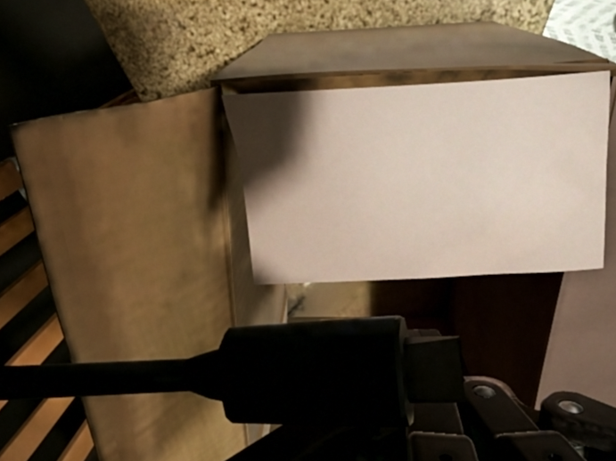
- up or down in the cam view to aim at the surface at (127,134)
A: down
B: up
- B
- Give me the fingertip distance to the surface at (608,216).
A: 23.8 centimetres
B: 11.4 centimetres
C: 49.5 centimetres
- B
- Does the end effector have to travel left to line up with the surface at (127,134)?
A: Yes
B: No
- A
- Compute the distance along the gripper's forward axis from the finger tips to the surface at (127,134).
- 2.2 centimetres.
